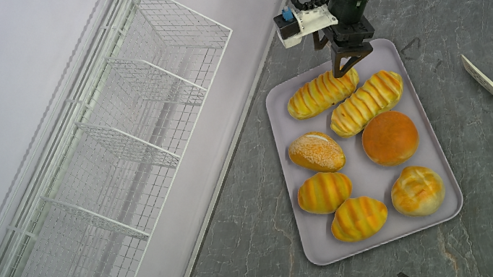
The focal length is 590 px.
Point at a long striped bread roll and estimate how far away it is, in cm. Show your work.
Position in the image: (299, 107)
Endpoints: (289, 112), (356, 72)
Size in the image = √((356 - 289)² + (112 - 72)²) = 78 px
True size ≈ 14.6 cm
Depth = focal length × true size / size in the image = 590 × 14.6 / 78 = 110.4 cm
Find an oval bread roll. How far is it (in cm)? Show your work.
Position in the image: (316, 151)
Endpoints: (290, 143), (346, 159)
Size in the image = √((346 - 290)² + (159 - 143)²) = 58 px
True size ≈ 10.9 cm
Depth = focal length × true size / size in the image = 590 × 10.9 / 58 = 110.9 cm
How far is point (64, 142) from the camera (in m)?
0.813
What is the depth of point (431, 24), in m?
1.093
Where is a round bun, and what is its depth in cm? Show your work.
Position in the image: (387, 133)
Endpoints: (365, 151), (415, 126)
Size in the image = √((415 - 365)² + (151 - 126)²) = 56 px
True size ≈ 9.2 cm
Depth = focal length × true size / size in the image = 590 × 9.2 / 56 = 96.9 cm
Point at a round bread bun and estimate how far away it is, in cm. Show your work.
Position in the image: (425, 189)
Endpoints: (406, 215), (430, 168)
Size in the image = √((430 - 406)² + (215 - 168)²) = 53 px
True size ≈ 8.3 cm
Depth = focal length × true size / size in the image = 590 × 8.3 / 53 = 92.4 cm
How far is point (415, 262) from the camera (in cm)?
90.8
